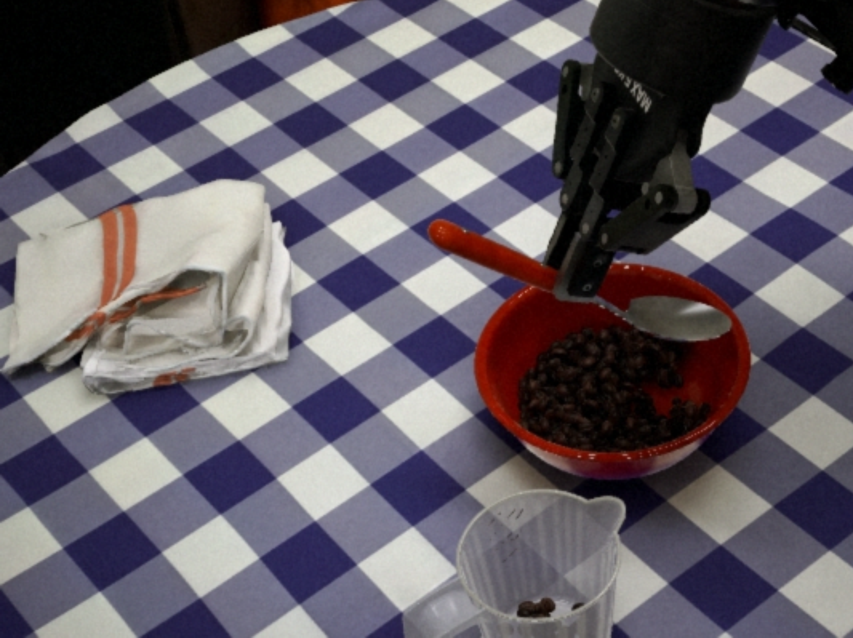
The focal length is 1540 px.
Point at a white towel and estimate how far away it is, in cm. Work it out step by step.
Location: (197, 245)
Opposite edges: (12, 317), (292, 263)
Apparent size = √((292 - 12)² + (317 - 263)²) = 285 px
Actual size ≈ 19.0 cm
Depth = focal length · actual size / apparent size = 1540 · 19.0 / 285 = 102.7 cm
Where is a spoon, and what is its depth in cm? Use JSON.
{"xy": [712, 325], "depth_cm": 82.5}
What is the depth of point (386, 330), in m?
1.023
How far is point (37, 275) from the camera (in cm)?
107.1
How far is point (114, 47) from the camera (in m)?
2.085
